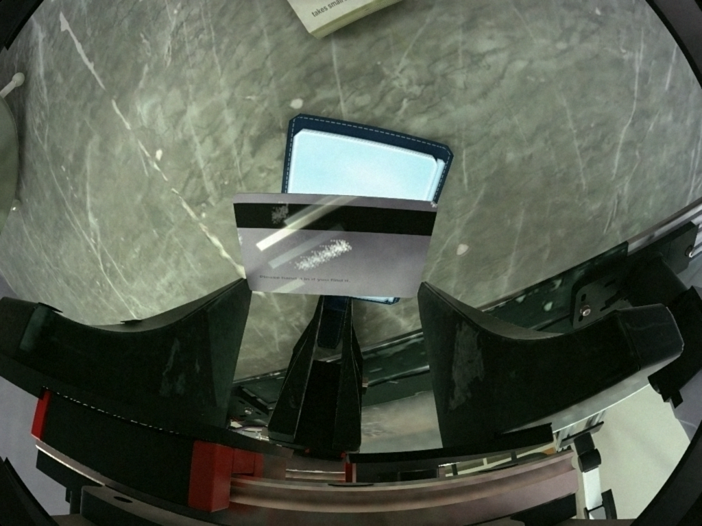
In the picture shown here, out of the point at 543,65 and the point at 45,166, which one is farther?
the point at 45,166

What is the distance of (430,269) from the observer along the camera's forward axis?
0.24m

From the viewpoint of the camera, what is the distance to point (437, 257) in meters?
0.23

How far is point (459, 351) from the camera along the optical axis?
9.5cm

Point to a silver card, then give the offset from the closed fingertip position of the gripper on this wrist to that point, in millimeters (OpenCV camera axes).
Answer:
(352, 256), offset (10, -9, -7)

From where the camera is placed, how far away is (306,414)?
22.5cm

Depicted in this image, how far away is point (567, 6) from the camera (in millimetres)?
107

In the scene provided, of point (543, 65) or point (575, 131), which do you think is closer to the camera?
point (543, 65)

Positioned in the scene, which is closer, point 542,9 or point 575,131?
point 542,9

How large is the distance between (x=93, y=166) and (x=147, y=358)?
23.5cm

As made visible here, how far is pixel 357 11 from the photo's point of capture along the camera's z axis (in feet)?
0.37

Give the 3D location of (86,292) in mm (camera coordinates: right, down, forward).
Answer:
(-341, 38, 281)

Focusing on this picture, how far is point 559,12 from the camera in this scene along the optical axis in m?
0.11

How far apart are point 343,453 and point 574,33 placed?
1.132 ft

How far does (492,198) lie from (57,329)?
0.23m

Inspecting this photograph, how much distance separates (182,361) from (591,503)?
99.4 centimetres

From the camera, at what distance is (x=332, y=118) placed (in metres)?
0.17

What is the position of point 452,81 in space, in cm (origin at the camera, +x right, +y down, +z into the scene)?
(6.1, -11.0, 15.3)
